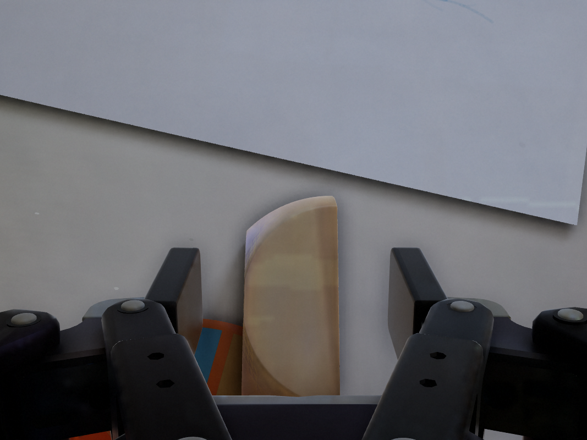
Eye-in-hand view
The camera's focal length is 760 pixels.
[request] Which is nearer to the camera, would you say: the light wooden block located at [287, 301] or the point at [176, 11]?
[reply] light wooden block located at [287, 301]
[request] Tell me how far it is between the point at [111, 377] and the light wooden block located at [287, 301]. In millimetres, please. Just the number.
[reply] 74
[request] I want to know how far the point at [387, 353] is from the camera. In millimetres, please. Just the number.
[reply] 211
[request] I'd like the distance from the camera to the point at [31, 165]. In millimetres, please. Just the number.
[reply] 228
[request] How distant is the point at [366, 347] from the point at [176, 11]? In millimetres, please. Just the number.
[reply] 122
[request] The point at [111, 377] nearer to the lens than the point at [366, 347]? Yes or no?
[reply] yes
